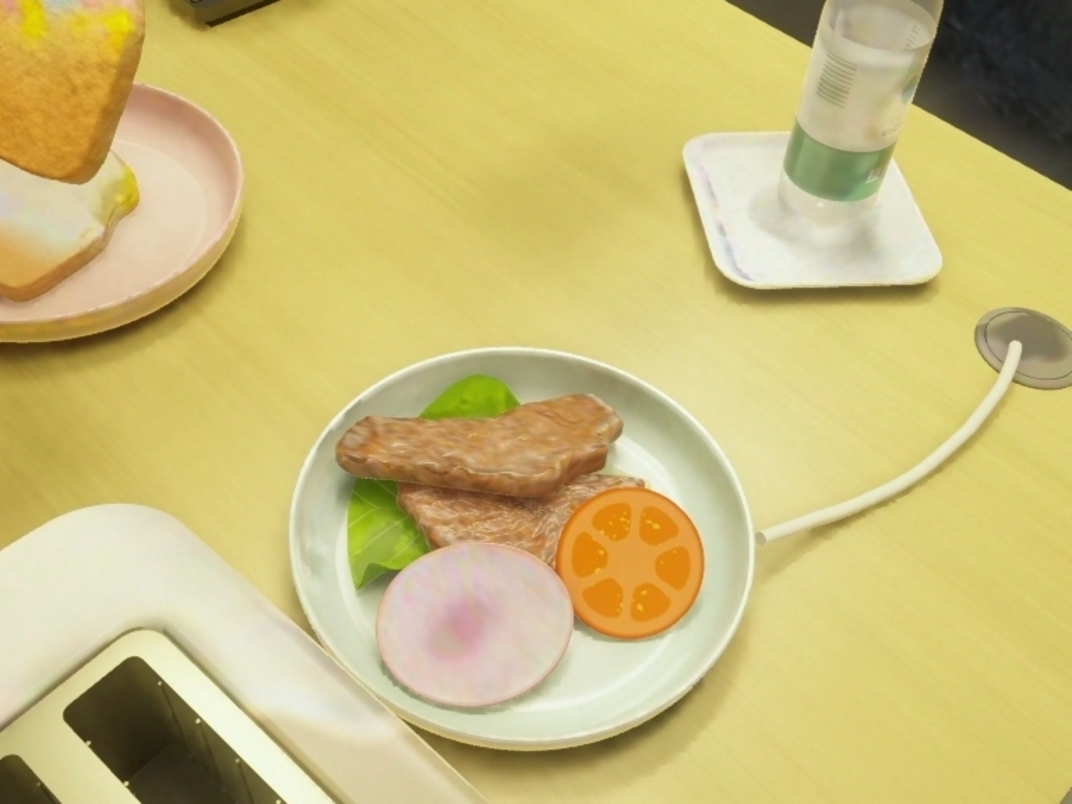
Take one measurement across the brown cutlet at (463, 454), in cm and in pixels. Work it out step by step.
Actual size ≈ 13.5 cm
Edge pixels: (340, 467), (618, 439)
Size in pixels = √((618 − 340)² + (467 − 439)²) = 279 px
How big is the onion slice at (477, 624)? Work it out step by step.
Actual size ≈ 8.6 cm
Edge pixels: (375, 624), (573, 624)
Size in pixels = 573 − 375 = 198 px
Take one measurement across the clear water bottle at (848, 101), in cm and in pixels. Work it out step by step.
Actual size ≈ 6.2 cm
Edge pixels: (801, 89), (905, 117)
Size in pixels = √((905 − 801)² + (117 − 89)²) = 108 px
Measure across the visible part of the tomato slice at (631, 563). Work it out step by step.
Actual size ≈ 6.8 cm
Edge pixels: (600, 492), (662, 632)
Size in pixels = √((662 − 600)² + (632 − 492)²) = 153 px
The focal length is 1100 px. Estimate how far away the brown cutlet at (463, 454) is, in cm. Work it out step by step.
Distance = focal length × actual size / size in pixels = 1100 × 13.5 / 279 = 53.2 cm
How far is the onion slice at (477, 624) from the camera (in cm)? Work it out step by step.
Distance = focal length × actual size / size in pixels = 1100 × 8.6 / 198 = 47.8 cm
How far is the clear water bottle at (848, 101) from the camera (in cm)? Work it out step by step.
Distance = focal length × actual size / size in pixels = 1100 × 6.2 / 108 = 63.1 cm
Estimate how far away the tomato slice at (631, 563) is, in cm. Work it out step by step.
Distance = focal length × actual size / size in pixels = 1100 × 6.8 / 153 = 48.9 cm
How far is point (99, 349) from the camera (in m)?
0.58
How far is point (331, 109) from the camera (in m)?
0.73
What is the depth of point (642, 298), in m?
0.64
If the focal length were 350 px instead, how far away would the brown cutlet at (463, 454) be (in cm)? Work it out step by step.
Distance = focal length × actual size / size in pixels = 350 × 13.5 / 279 = 16.9 cm
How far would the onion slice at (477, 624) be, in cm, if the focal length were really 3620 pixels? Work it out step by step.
Distance = focal length × actual size / size in pixels = 3620 × 8.6 / 198 = 157.2 cm
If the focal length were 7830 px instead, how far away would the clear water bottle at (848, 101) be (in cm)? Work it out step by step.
Distance = focal length × actual size / size in pixels = 7830 × 6.2 / 108 = 449.5 cm
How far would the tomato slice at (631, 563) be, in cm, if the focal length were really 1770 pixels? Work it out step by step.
Distance = focal length × actual size / size in pixels = 1770 × 6.8 / 153 = 78.7 cm
